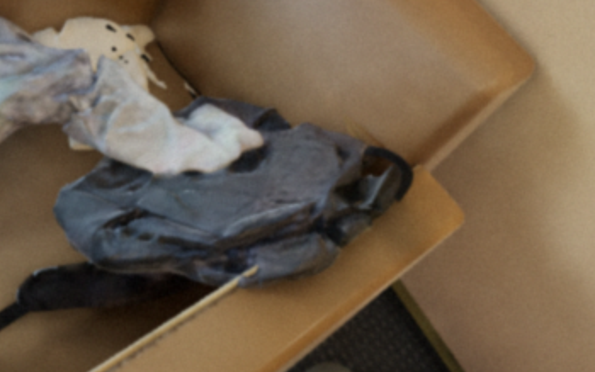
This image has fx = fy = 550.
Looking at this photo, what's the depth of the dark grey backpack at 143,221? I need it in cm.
68.6

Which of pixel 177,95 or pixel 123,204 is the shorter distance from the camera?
pixel 123,204

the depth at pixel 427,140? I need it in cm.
76.3

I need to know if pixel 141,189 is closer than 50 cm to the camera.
No.

